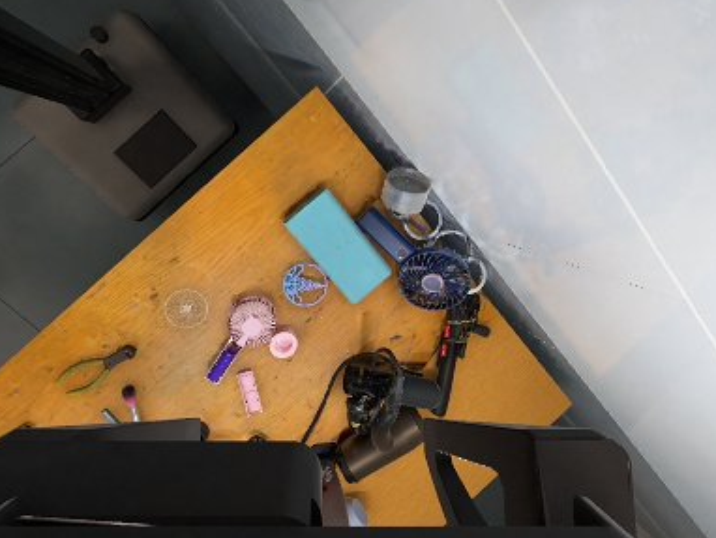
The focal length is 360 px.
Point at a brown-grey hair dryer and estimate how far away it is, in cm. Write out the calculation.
Location: (366, 458)
Opposite edges: (350, 483), (409, 406)
Size in the image = √((409 − 350)² + (483 − 406)²) = 97 px
Actual size ≈ 14.7 cm
Distance from the camera = focal length × actual size ÷ size in the image = 360 × 14.7 ÷ 97 = 54.6 cm
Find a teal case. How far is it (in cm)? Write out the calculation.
Location: (343, 263)
Opposite edges: (304, 204), (374, 288)
Size in the image = √((374 − 304)² + (288 − 204)²) = 109 px
Actual size ≈ 16.9 cm
Distance from the camera = focal length × actual size ÷ size in the image = 360 × 16.9 ÷ 109 = 55.8 cm
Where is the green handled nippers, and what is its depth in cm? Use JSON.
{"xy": [117, 355], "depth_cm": 51.9}
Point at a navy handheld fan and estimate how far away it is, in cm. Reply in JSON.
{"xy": [418, 280], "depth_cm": 56.2}
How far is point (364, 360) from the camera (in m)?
0.599
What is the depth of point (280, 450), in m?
0.071
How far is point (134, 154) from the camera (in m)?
1.108
